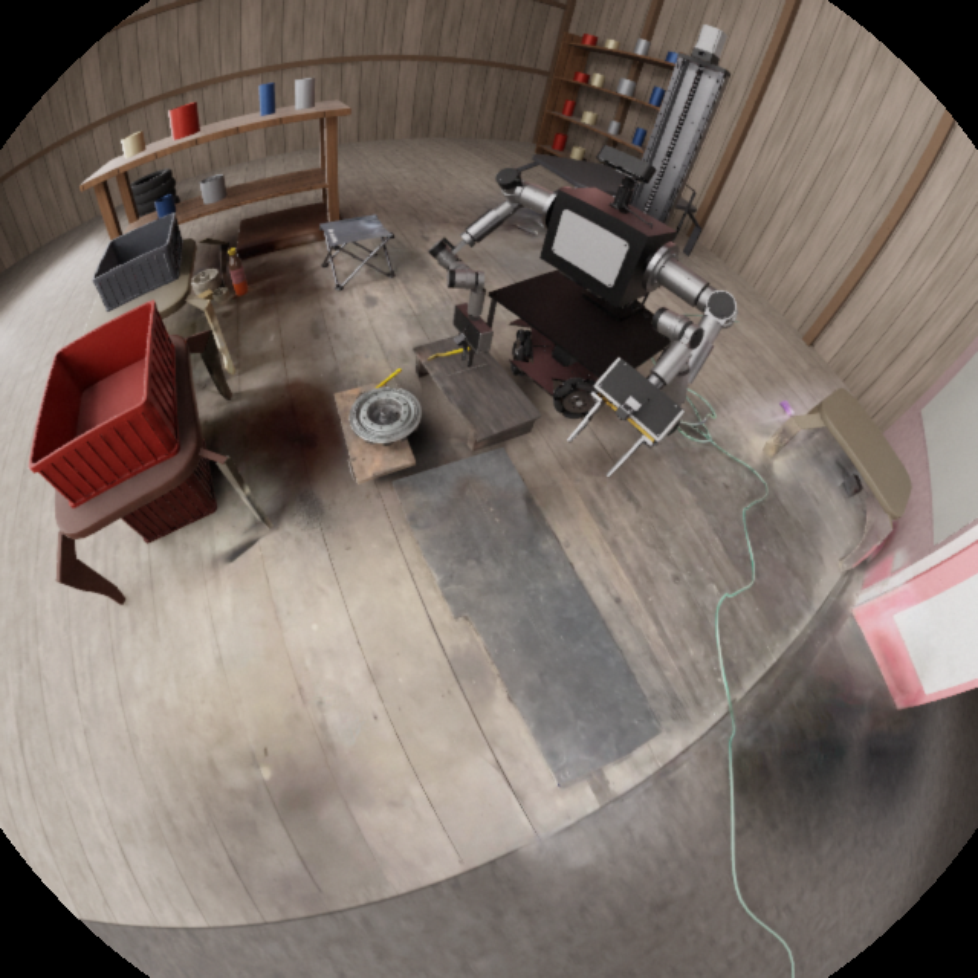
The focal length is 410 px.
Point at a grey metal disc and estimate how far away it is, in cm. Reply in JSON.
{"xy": [393, 419], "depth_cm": 115.7}
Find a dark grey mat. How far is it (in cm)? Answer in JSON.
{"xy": [593, 688], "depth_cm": 94.8}
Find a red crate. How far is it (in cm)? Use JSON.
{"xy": [104, 440], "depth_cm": 55.5}
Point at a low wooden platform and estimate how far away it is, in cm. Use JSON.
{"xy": [505, 417], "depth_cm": 124.4}
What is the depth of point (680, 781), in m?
0.833
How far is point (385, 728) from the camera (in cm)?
83.4
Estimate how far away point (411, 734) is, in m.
0.836
